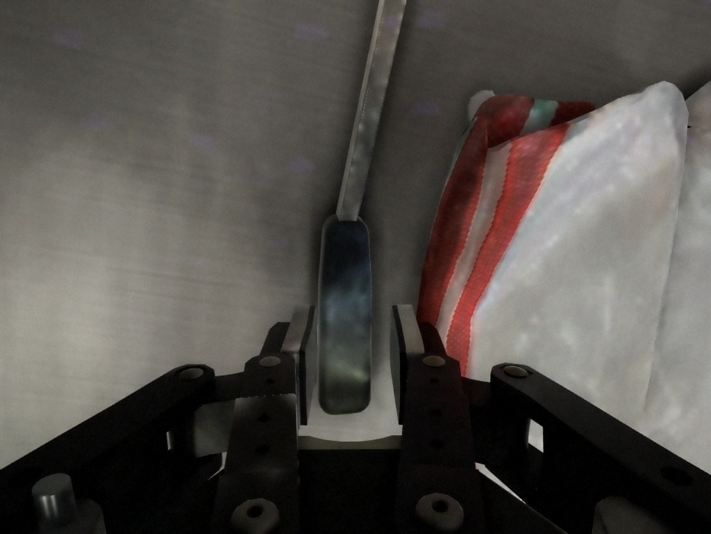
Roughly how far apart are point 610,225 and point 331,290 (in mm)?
93

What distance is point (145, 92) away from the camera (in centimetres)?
15.9

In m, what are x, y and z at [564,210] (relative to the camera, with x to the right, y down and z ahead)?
(0.065, -0.018, 0.163)

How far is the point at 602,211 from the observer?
0.543ft

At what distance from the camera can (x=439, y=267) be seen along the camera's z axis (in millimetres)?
156

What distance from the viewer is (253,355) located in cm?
19.4

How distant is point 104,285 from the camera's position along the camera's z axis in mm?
176

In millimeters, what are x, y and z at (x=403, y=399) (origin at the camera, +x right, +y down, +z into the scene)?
(13, 35, 137)

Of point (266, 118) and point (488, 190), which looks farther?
point (266, 118)

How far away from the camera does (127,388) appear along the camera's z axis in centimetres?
19.0

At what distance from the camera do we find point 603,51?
6.99 inches

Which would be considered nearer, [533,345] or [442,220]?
[442,220]

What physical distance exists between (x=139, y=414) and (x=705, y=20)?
0.214m

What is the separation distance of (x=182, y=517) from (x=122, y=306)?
0.116 meters

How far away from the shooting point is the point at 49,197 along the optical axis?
0.164m

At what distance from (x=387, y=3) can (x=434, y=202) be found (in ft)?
0.225
